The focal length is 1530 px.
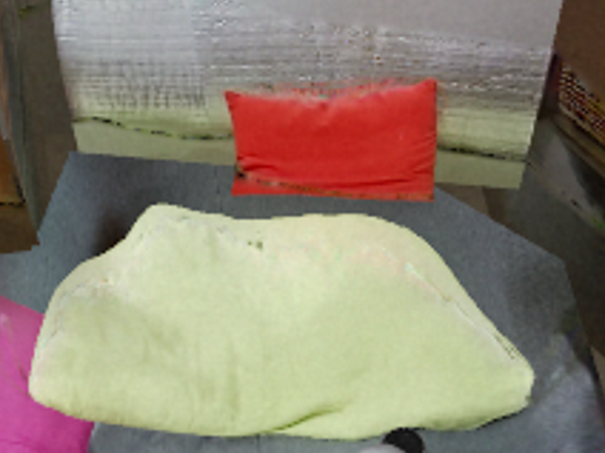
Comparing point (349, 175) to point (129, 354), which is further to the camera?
point (349, 175)

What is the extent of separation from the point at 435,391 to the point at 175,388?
19.59 inches

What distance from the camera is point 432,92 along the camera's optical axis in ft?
10.127

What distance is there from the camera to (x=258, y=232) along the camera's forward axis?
3095 mm

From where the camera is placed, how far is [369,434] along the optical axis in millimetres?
2954

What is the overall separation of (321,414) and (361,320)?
0.655 feet

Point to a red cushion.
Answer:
(389, 135)

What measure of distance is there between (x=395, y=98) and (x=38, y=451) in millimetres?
987

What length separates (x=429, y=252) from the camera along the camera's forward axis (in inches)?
121.73

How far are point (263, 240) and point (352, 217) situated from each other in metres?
0.194

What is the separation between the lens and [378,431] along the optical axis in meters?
2.955

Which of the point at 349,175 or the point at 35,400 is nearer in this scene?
the point at 35,400

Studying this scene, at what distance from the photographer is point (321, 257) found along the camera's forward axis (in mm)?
3067

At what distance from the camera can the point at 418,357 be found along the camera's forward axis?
2.973 meters

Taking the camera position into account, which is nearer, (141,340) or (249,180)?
(141,340)

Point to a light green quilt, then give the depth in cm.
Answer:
(275,331), 298.1 cm

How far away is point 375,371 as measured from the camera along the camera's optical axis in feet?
9.754

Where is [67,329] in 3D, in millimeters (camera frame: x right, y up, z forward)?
(-439, -192, 2849)

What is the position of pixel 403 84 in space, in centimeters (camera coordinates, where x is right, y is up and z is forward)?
(20.4, 28.7, 307.6)
